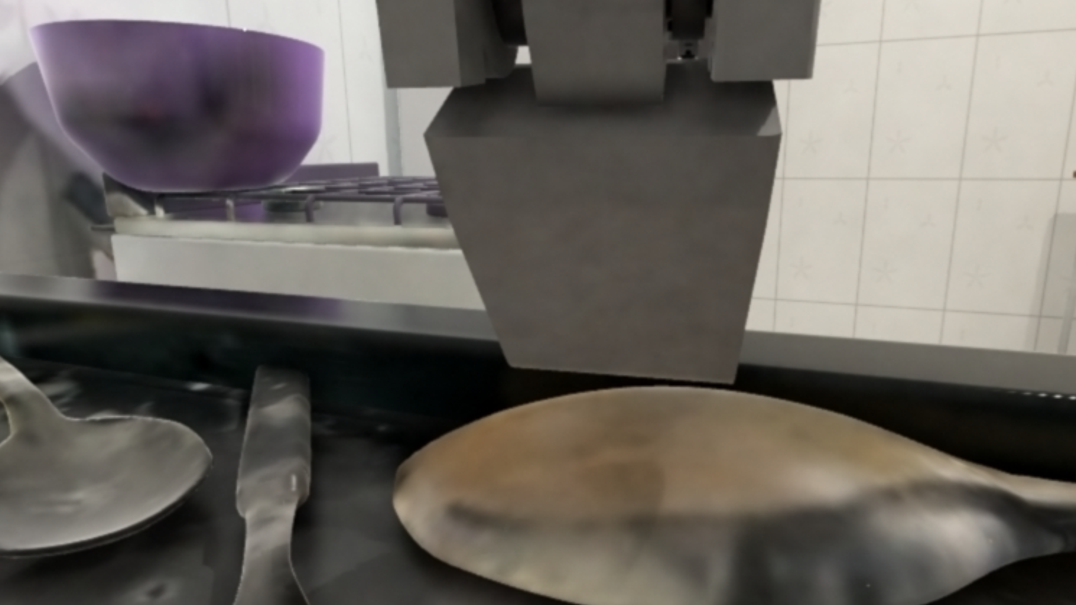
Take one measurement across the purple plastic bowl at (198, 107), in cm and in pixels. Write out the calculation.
Physical size ≈ 18.4 cm
Edges: (170, 191), (177, 21)
Apparent size = √((177 - 170)² + (191 - 21)²) = 170 px
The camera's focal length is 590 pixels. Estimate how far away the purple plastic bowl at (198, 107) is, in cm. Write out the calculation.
Distance from the camera = focal length × physical size / apparent size = 590 × 18.4 / 170 = 63.9 cm
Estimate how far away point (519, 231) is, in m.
0.07
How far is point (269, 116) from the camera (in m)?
0.65
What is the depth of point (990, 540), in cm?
9.2
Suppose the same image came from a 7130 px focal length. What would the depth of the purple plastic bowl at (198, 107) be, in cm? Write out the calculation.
Distance from the camera = focal length × physical size / apparent size = 7130 × 18.4 / 170 = 771.7 cm
